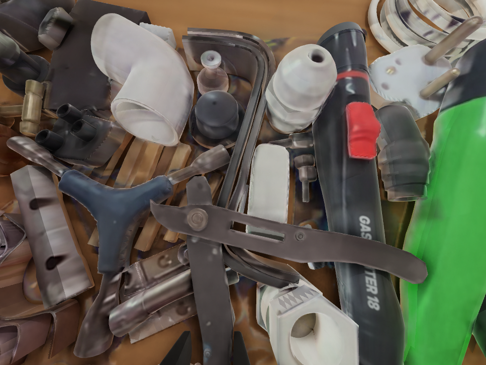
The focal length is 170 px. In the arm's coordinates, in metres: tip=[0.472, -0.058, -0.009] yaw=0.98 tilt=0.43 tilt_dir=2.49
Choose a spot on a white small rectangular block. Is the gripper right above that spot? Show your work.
White small rectangular block: pixel (273, 181)
Where the gripper would land: (215, 327)
Error right in the image ≈ 0.031 m
Error up in the image ≈ 0.077 m
Image right, in the arm's axes = (cos(yaw), sin(yaw)) = (cos(0.98), sin(0.98)) = (0.557, 0.830)
Image up, in the arm's axes = (-sin(yaw), cos(yaw)) = (-0.830, 0.557)
Move = error right * image right + error up * image up = 0.031 * (0.557, 0.830) + 0.077 * (-0.830, 0.557) = (-0.047, 0.069) m
Goal = tip + move = (0.472, -0.058) + (-0.047, 0.069) = (0.425, 0.011) m
Length of the move = sqrt((-0.047)^2 + 0.069^2) = 0.083 m
Lined up (within 0.02 m)? 0.083 >= 0.02, so no
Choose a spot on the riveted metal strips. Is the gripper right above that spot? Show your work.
Riveted metal strips: pixel (202, 237)
Where the gripper would land: (215, 327)
Error right in the image ≈ -0.004 m
Error up in the image ≈ 0.049 m
Image right, in the arm's axes = (cos(yaw), sin(yaw)) = (cos(0.98), sin(0.98)) = (0.557, 0.830)
Image up, in the arm's axes = (-sin(yaw), cos(yaw)) = (-0.830, 0.557)
Move = error right * image right + error up * image up = -0.004 * (0.557, 0.830) + 0.049 * (-0.830, 0.557) = (-0.043, 0.024) m
Goal = tip + move = (0.472, -0.058) + (-0.043, 0.024) = (0.429, -0.034) m
Length of the move = sqrt((-0.043)^2 + 0.024^2) = 0.049 m
Lined up (within 0.02 m)? 0.049 >= 0.02, so no
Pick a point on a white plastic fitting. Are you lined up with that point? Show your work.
White plastic fitting: pixel (310, 87)
Where the gripper would land: (215, 327)
Error right in the image ≈ 0.044 m
Error up in the image ≈ 0.115 m
Image right, in the arm's axes = (cos(yaw), sin(yaw)) = (cos(0.98), sin(0.98)) = (0.557, 0.830)
Image up, in the arm's axes = (-sin(yaw), cos(yaw)) = (-0.830, 0.557)
Move = error right * image right + error up * image up = 0.044 * (0.557, 0.830) + 0.115 * (-0.830, 0.557) = (-0.071, 0.101) m
Goal = tip + move = (0.472, -0.058) + (-0.071, 0.101) = (0.401, 0.043) m
Length of the move = sqrt((-0.071)^2 + 0.101^2) = 0.123 m
Lined up (within 0.02 m)? 0.123 >= 0.02, so no
